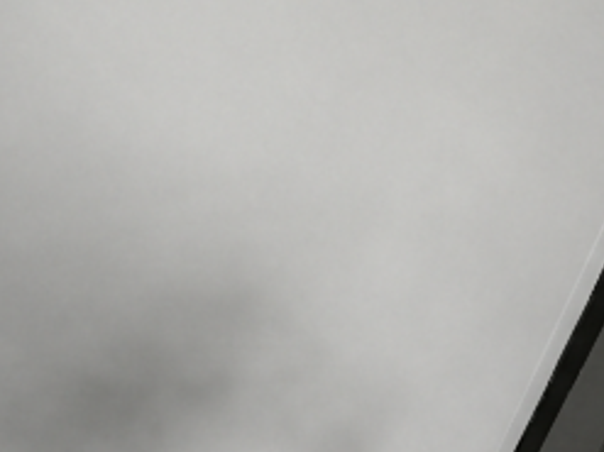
(1) the depth at pixel (84, 321)? Round it. Tell me briefly.
Solution: Looks like 30 centimeters.
(2) Pixel (385, 335) — depth? Round it. Tell me briefly.
Solution: Close to 35 centimeters.
(3) Between pixel (504, 421) and pixel (184, 174), what's closest to the camera? Tell me briefly.
Solution: pixel (184, 174)
(4) How far from the camera would you say pixel (62, 382) is? Round it. Tell me briefly.
Solution: Around 31 centimeters.
(5) From where this photo was taken, how far away is pixel (233, 284)? Round it. Tell me briefly.
Solution: About 31 centimeters from the camera.
